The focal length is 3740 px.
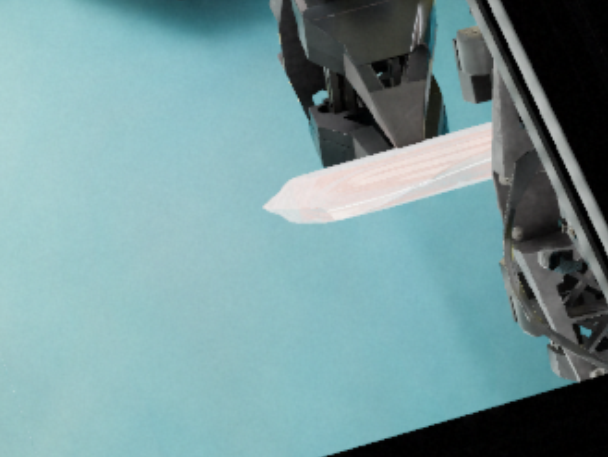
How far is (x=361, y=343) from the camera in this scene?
1866 millimetres

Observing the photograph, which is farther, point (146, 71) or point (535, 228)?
point (146, 71)

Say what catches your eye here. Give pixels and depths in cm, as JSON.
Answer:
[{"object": "clear zip bag", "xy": [470, 167], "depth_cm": 146.7}]

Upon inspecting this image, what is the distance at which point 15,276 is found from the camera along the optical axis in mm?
1899

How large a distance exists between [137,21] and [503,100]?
2.232 ft

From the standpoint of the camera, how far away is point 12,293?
1.893 m

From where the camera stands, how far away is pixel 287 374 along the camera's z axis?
1856 millimetres

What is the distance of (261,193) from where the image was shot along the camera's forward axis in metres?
1.925

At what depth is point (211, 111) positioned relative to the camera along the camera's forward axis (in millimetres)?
1958

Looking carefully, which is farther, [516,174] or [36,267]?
[36,267]

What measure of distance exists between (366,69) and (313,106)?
6.9 cm

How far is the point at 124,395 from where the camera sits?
1853 mm

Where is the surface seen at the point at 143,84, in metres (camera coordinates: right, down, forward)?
(-0.085, -0.076, 1.971)

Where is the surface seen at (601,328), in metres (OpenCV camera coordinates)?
(0.109, 0.037, 1.371)

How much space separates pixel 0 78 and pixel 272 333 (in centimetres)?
22.3

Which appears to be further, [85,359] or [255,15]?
[255,15]

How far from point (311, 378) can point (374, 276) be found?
69 mm

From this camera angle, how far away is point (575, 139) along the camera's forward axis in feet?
2.033
